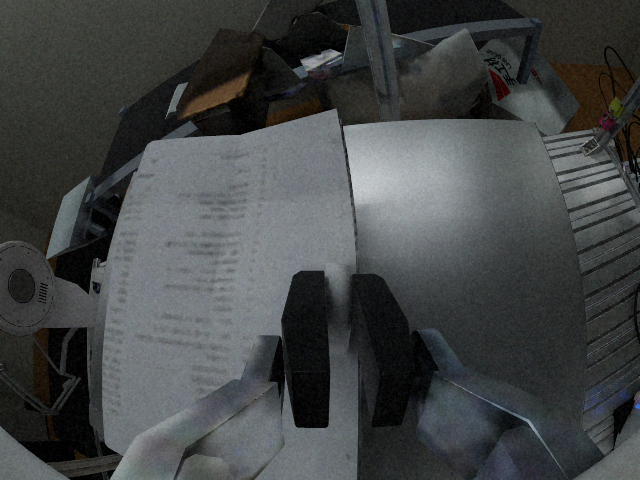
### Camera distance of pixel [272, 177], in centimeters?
15.5 cm

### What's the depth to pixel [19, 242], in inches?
14.4 in

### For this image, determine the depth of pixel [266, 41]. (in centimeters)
93.4 cm

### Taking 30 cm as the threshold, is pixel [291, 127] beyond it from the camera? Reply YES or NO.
NO

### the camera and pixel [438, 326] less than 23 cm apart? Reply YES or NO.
YES

